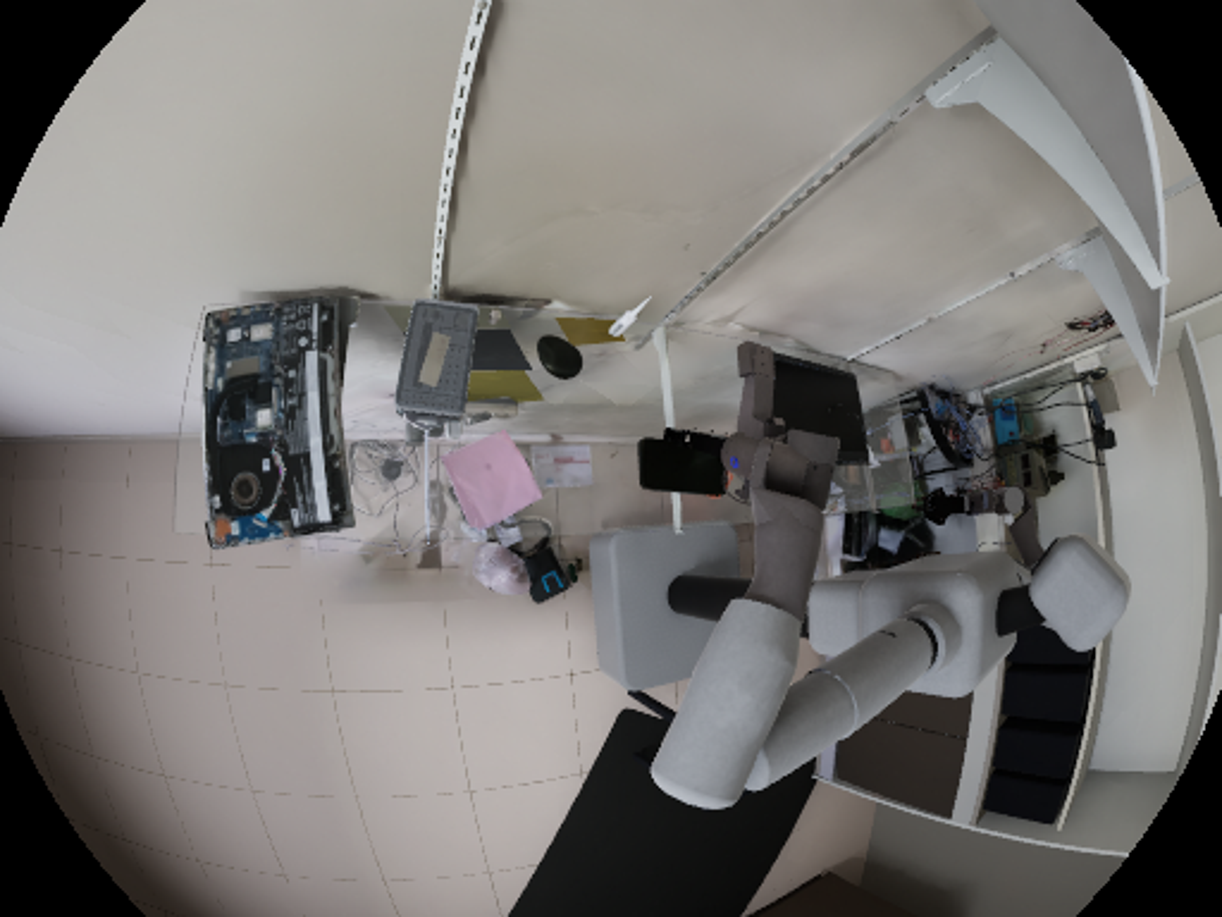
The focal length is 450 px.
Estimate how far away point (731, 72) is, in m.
0.283
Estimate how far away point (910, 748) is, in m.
1.285
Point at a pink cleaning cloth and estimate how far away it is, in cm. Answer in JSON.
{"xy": [488, 490], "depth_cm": 58.9}
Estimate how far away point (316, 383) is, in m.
0.499
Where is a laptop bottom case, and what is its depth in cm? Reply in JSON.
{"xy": [294, 352], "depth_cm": 49.0}
